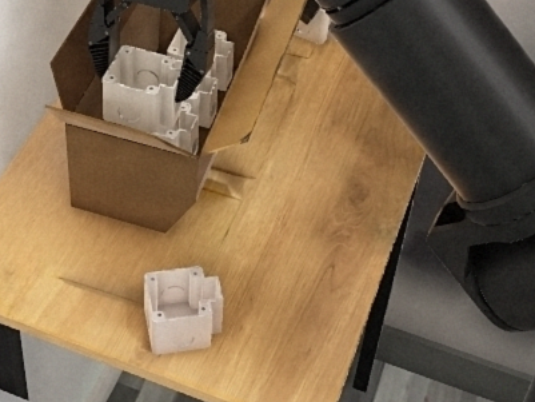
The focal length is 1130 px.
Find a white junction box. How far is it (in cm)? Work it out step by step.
Location: (144, 83)
Endpoints: (102, 79), (174, 98)
Apparent size = √((174 − 102)² + (98 − 79)²) = 74 px
Physical size ≈ 7.0 cm
Depth = focal length × physical size / apparent size = 1130 × 7.0 / 74 = 106.9 cm
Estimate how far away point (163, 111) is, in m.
1.08
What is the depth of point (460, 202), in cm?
70.1
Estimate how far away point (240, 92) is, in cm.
111.2
